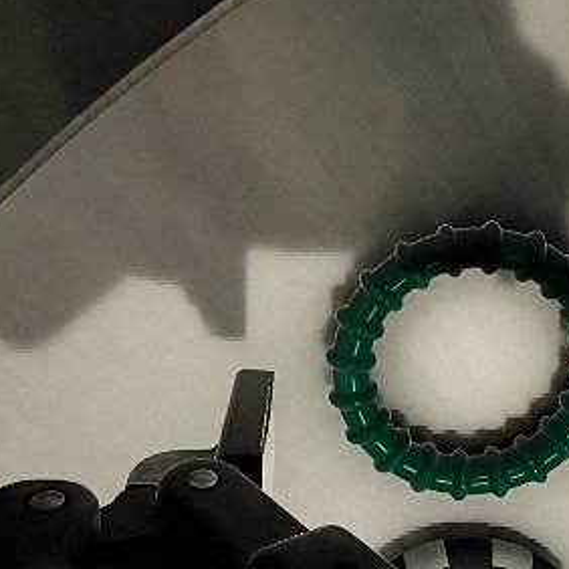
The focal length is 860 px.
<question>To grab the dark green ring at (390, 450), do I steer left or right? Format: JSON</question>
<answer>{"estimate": "left"}</answer>
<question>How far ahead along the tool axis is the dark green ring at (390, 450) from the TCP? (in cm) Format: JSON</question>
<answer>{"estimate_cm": 1.4}</answer>
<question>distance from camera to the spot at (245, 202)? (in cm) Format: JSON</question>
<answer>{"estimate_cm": 18.2}</answer>
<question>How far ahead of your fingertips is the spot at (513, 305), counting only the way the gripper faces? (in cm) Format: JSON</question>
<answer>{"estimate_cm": 2.5}</answer>
